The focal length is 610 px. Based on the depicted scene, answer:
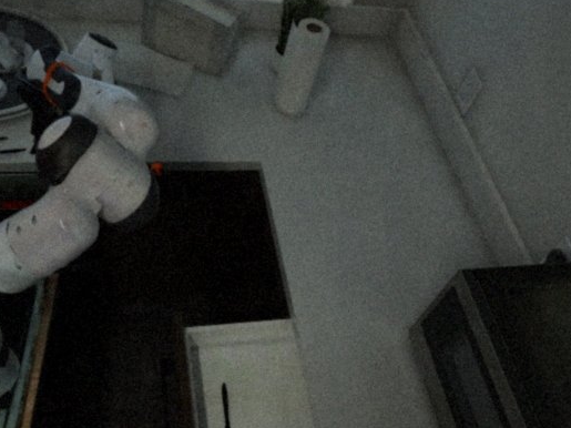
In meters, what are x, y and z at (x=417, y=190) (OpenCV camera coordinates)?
(0.377, -0.068, 1.739)

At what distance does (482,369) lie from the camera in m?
1.15

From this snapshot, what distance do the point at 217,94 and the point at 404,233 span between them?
67.9 centimetres

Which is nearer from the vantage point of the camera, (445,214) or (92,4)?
(445,214)

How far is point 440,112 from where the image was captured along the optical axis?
6.192 feet

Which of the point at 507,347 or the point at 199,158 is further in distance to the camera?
the point at 199,158

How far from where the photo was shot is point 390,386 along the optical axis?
1353mm

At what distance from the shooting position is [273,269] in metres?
1.61

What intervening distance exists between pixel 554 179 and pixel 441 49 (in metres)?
0.65

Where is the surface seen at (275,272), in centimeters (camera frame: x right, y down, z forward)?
(-2.6, 15.2, 158.7)

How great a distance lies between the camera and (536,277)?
4.052 ft

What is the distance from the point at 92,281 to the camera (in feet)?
6.66

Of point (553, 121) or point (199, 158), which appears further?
point (199, 158)

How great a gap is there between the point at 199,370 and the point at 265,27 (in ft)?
3.85

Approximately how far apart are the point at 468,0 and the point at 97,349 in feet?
5.46

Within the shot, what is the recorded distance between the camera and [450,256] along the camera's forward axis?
5.305ft

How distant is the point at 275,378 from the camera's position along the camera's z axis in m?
1.46
